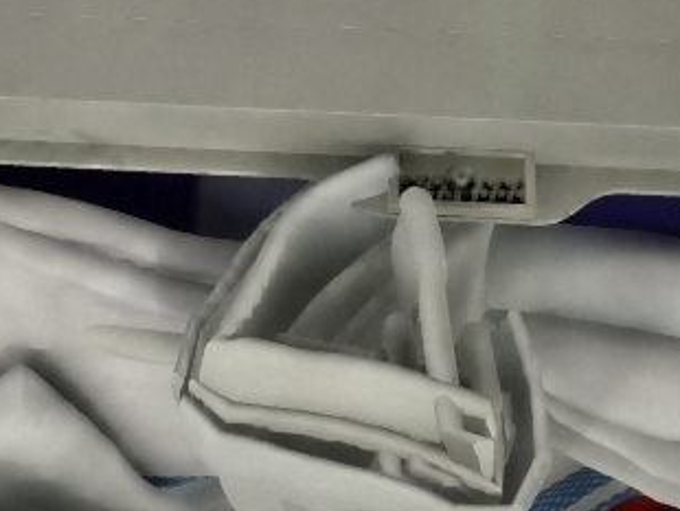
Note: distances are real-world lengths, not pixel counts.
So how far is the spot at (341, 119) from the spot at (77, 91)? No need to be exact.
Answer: 0.04 m
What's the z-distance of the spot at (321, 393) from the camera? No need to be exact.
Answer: 0.29 m
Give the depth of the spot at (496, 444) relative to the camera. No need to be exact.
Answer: 0.29 m
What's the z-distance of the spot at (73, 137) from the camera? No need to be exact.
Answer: 0.31 m
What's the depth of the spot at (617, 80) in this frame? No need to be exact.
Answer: 0.31 m
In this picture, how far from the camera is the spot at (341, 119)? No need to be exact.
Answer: 0.31 m
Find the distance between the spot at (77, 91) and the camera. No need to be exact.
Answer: 0.30 m
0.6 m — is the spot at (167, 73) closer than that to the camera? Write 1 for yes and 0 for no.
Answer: 1
